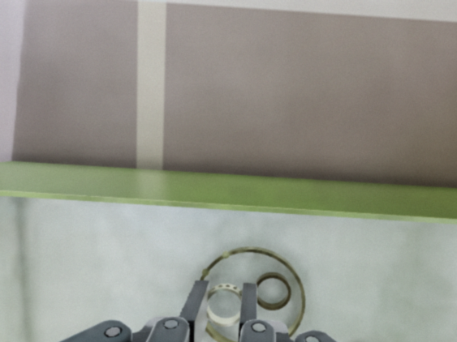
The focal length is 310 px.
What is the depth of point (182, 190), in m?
0.113
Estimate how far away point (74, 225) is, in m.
0.171
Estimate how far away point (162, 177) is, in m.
0.141
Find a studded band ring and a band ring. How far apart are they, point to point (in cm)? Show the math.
Studded band ring: pixel (234, 319), depth ≈ 15.5 cm
Band ring: pixel (269, 274), depth ≈ 17.0 cm
Difference in the image plane ≈ 2.6 cm
Depth difference = 17.0 - 15.5 = 1.5 cm
Distance = √(difference in the image plane² + depth difference²) = √(2.6² + 1.5²) = 3.0 cm
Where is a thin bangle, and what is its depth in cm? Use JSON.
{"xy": [291, 332], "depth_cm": 17.2}
